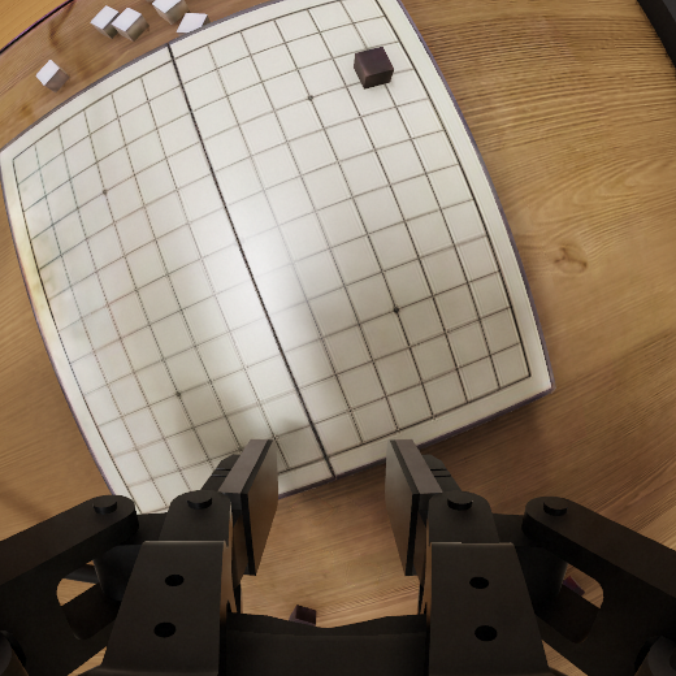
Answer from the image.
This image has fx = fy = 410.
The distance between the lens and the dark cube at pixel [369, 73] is 5 inches.
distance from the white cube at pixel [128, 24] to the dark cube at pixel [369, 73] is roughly 5 inches
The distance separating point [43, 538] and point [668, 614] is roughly 4 inches.
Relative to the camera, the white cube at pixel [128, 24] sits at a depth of 5 inches.
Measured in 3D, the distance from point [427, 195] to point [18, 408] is 8 inches.
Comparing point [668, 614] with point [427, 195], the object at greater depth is point [427, 195].
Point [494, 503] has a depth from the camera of 7 inches.
